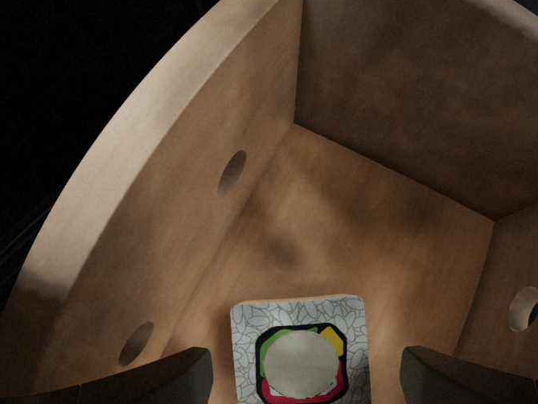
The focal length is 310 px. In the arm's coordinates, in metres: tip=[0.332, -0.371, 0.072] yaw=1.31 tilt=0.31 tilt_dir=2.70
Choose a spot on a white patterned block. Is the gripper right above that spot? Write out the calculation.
White patterned block: at (324, 368)
Where the gripper would land: (304, 365)
Offset right in the picture: about 0.006 m
Offset up in the picture: about -0.002 m
Picture right, in the arm's axes = (cos(yaw), sin(yaw)) = (cos(1.31), sin(1.31)) = (0.258, 0.966)
Picture up, in the arm's axes = (-sin(yaw), cos(yaw)) = (-0.966, 0.258)
Move = offset right * picture right + offset up * picture up = 0.006 * (0.258, 0.966) + (-0.002) * (-0.966, 0.258) = (0.003, 0.005) m
Target = tip + move = (0.332, -0.371) + (0.003, 0.005) = (0.335, -0.366) m
Length of the move = sqrt(0.003^2 + 0.005^2) = 0.006 m
Lined up (within 0.02 m)? 0.006 < 0.02, so yes
